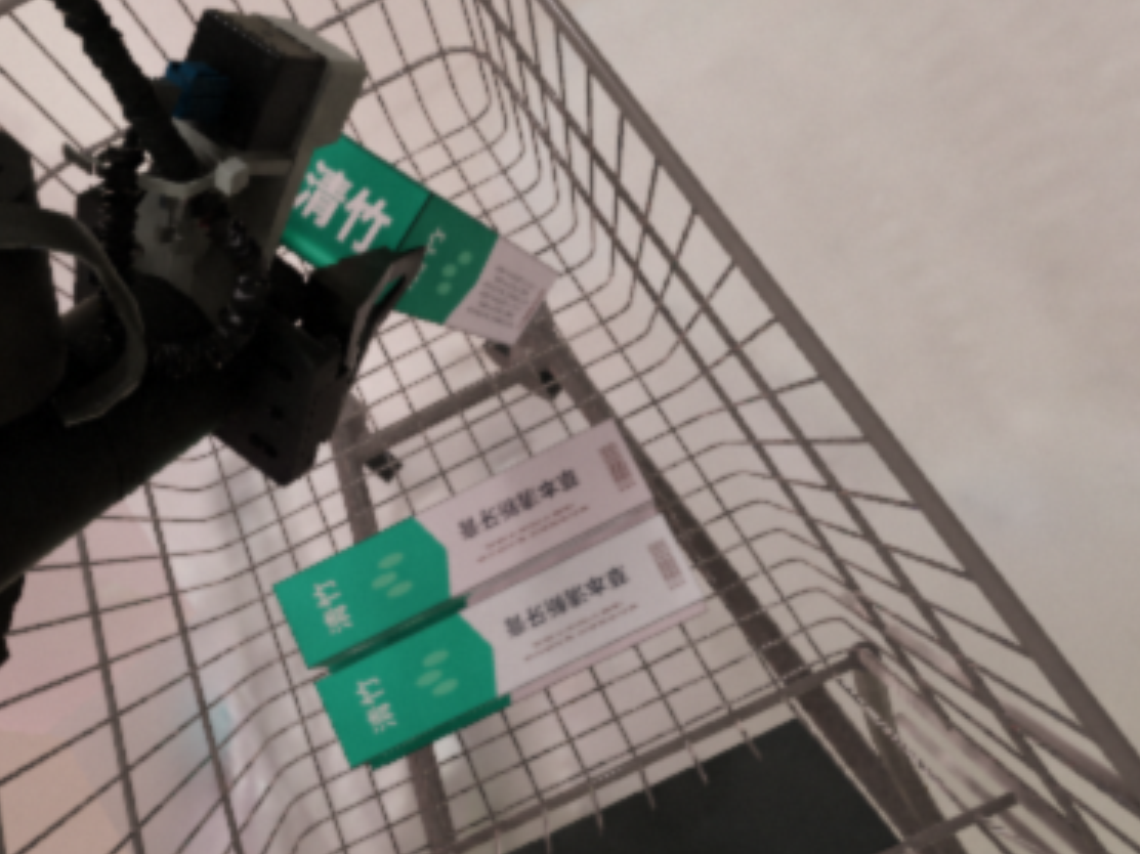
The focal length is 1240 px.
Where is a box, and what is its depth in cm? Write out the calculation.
Pixel: (456, 560)
Edge pixels: (292, 631), (633, 461)
Span in pixels = √((633 - 292)² + (631 - 461)²) = 381 px
Actual span ≈ 21.8 cm
Distance = focal length · actual span / span in pixels = 1240 · 21.8 / 381 = 71.0 cm
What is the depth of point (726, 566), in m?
1.055
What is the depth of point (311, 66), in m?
0.339
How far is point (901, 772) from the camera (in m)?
0.894
